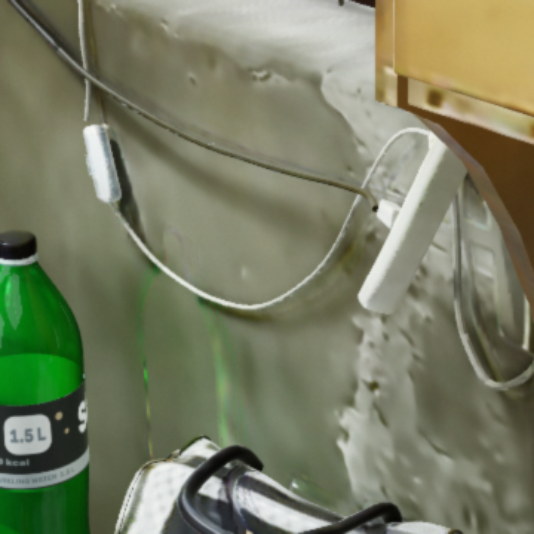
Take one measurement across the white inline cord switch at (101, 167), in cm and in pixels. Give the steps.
Physical span ≈ 5.8 cm
Edges: (92, 126), (109, 201)
Apparent span = √((109 − 92)² + (201 − 126)²) = 77 px
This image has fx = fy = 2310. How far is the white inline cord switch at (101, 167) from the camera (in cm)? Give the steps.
Depth = focal length × physical span / apparent span = 2310 × 5.8 / 77 = 174.0 cm
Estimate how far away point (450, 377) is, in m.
1.58
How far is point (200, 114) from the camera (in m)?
1.67
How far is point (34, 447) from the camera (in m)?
1.68
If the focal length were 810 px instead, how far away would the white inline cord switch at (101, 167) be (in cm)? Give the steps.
Depth = focal length × physical span / apparent span = 810 × 5.8 / 77 = 61.0 cm
